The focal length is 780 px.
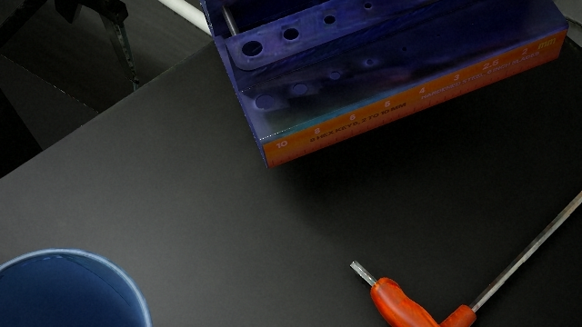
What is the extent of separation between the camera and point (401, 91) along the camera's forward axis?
1.450 feet

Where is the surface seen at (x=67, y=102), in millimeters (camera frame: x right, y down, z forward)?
(-418, -115, 1462)

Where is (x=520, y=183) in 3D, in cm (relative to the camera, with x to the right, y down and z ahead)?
(14.9, 1.3, 50.8)

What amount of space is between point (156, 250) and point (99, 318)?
0.291 ft

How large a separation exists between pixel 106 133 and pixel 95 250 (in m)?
0.09

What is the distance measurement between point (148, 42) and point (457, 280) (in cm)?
139.6

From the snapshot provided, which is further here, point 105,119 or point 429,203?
point 105,119

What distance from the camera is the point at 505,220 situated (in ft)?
1.63

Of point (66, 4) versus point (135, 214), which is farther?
point (66, 4)

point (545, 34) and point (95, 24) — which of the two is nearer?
point (545, 34)

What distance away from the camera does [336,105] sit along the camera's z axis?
439 millimetres

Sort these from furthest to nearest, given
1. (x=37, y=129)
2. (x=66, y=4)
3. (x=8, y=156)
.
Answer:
(x=37, y=129) > (x=8, y=156) > (x=66, y=4)

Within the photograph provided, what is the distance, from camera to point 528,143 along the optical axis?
0.52 m

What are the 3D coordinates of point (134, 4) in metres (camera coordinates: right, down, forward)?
(-0.364, -0.368, 1.813)

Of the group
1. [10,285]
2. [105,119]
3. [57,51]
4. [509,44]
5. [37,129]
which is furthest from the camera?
[57,51]

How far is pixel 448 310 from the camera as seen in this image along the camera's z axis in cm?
47.0

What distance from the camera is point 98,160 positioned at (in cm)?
52.4

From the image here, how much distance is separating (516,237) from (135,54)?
1.38m

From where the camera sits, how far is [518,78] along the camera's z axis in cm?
54.5

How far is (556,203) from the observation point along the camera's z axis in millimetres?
500

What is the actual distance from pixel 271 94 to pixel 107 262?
14.9 centimetres

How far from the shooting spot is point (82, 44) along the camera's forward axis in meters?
1.77

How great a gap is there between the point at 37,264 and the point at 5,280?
0.050ft
